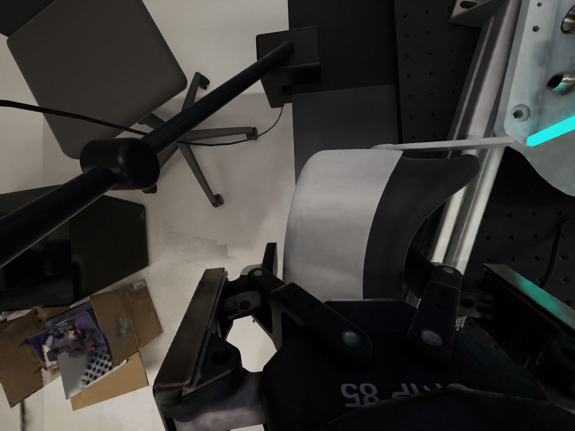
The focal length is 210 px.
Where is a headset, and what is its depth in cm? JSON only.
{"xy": [342, 200], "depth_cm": 12.6}
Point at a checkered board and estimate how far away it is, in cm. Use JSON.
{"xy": [96, 366], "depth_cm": 88.8}
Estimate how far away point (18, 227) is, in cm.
8.9
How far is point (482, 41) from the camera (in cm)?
24.2
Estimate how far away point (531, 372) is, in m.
0.070
